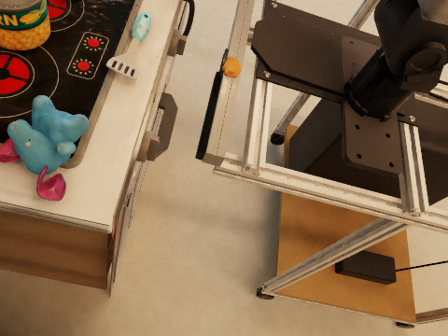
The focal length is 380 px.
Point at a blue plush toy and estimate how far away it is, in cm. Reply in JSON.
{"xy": [35, 152], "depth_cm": 33.3}
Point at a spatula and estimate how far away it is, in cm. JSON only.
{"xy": [140, 34], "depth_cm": 46.5}
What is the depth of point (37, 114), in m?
0.353
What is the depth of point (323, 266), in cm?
63.5
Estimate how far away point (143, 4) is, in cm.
50.2
